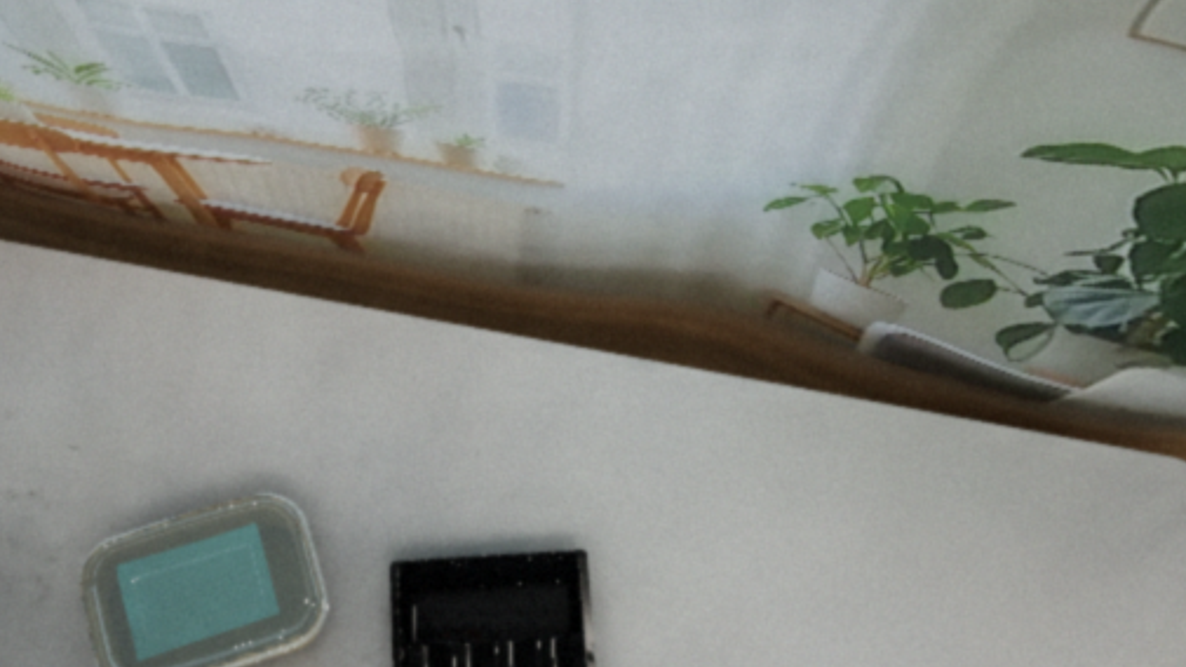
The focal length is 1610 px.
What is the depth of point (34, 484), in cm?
125.1
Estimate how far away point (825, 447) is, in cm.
126.2
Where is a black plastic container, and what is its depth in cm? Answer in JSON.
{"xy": [480, 649], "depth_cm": 117.4}
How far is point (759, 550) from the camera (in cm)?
123.0
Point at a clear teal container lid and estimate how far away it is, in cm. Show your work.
Location: (250, 553)
Edge pixels: (89, 626), (319, 560)
Span in the image = sqrt((319 - 89)**2 + (626 - 560)**2) = 239 px
Physical span ~ 16.9 cm
Distance = focal length * physical span / span in the image = 1610 * 16.9 / 239 = 113.8 cm
